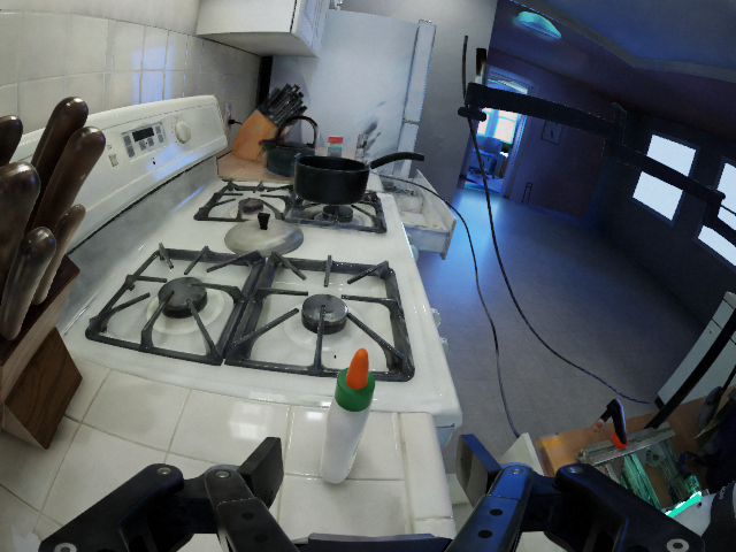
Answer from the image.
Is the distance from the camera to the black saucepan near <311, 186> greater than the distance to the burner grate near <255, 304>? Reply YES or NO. YES
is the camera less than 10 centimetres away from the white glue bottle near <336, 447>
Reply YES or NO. NO
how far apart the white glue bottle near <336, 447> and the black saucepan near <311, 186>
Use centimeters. roughly 60.3 centimetres
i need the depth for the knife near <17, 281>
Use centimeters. 9.2 centimetres or so.
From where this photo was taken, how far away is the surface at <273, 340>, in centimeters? It's roughly 43.6 centimetres from the lens.
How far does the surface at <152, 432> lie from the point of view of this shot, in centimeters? That's 24.2 centimetres.
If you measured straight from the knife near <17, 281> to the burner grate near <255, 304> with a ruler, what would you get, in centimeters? About 35.8 centimetres.
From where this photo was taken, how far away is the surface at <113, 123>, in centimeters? Around 37.5 centimetres.
